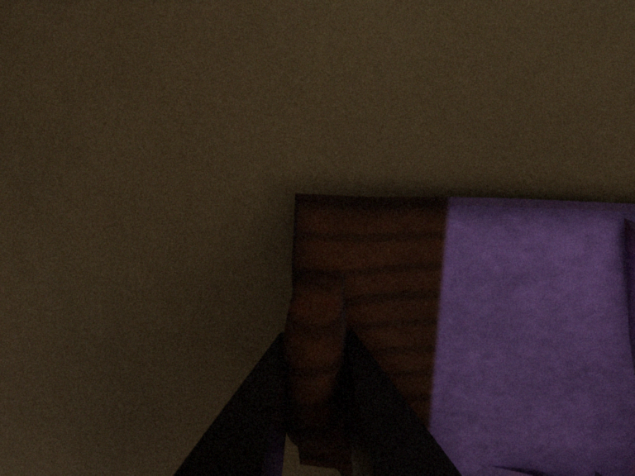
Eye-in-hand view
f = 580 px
distance the surface at 52,125 and the surface at 601,259
[1] 18 cm
[2] 81 cm
[3] 9 cm
[4] 38 cm
[1] 18 cm

distance the surface at 408,305 and the surface at 47,322
[1] 12 cm
[2] 23 cm
[3] 6 cm
[2] 23 cm

distance the surface at 393,205 and the surface at 422,362
[1] 4 cm
[2] 2 cm
[1] 4 cm

How far does the surface at 601,259 lie from the point of view of this shot?
[1] 22 cm
[2] 7 cm
[3] 12 cm
[3] 12 cm

what depth is the surface at 47,322 at
[1] 15 cm
[2] 30 cm
[3] 60 cm
[2] 30 cm

